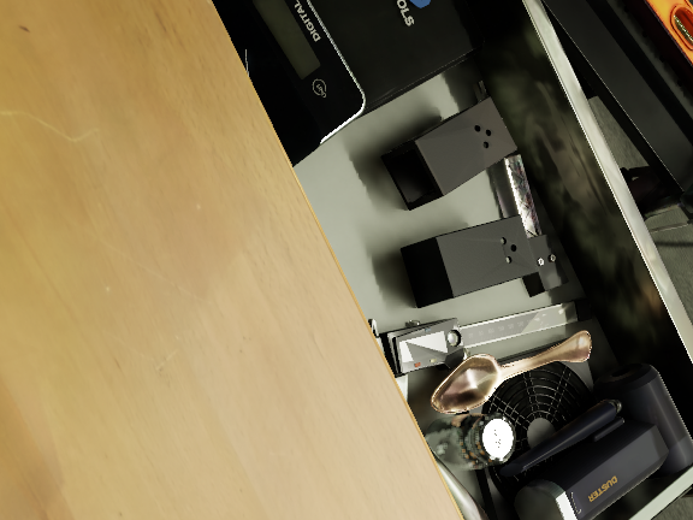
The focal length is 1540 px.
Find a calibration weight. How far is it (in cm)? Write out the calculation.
Location: (477, 441)
Opposite edges: (467, 414), (475, 469)
Apparent size = √((475 − 467)² + (469 − 414)²) = 56 px
Actual size ≈ 3.8 cm
Distance = focal length × actual size / apparent size = 1540 × 3.8 / 56 = 104.5 cm
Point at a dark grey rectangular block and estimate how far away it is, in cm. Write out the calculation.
Location: (407, 164)
Opposite edges: (396, 185), (503, 123)
Apparent size = √((503 − 396)² + (185 − 123)²) = 124 px
Actual size ≈ 9.1 cm
Distance = focal length × actual size / apparent size = 1540 × 9.1 / 124 = 113.0 cm
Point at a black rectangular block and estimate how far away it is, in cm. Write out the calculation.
Location: (439, 277)
Opposite edges: (409, 277), (529, 241)
Apparent size = √((529 − 409)² + (277 − 241)²) = 125 px
Actual size ≈ 9.2 cm
Distance = focal length × actual size / apparent size = 1540 × 9.2 / 125 = 113.3 cm
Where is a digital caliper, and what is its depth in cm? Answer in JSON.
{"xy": [406, 354], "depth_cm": 106.6}
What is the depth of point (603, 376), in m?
1.174
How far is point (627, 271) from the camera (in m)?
1.156
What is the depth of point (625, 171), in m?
1.360
